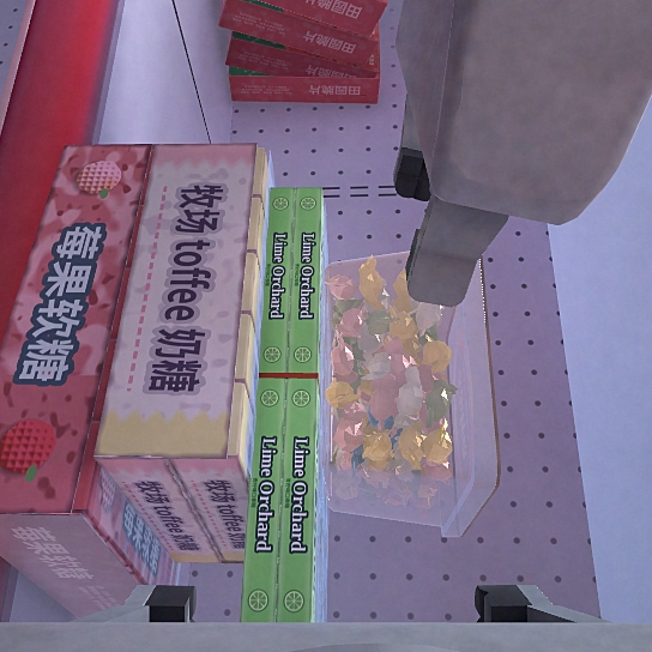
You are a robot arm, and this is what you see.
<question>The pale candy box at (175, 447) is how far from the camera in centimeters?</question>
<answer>approximately 21.3 cm</answer>
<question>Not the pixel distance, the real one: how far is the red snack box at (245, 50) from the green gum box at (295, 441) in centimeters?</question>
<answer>approximately 50.1 cm</answer>
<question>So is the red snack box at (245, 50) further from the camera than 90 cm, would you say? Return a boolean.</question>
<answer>false</answer>
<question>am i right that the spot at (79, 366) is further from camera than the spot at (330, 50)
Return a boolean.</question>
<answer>false</answer>
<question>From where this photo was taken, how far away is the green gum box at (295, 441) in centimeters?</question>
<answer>approximately 23.3 cm</answer>
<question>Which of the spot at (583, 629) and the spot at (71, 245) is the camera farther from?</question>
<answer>the spot at (71, 245)</answer>
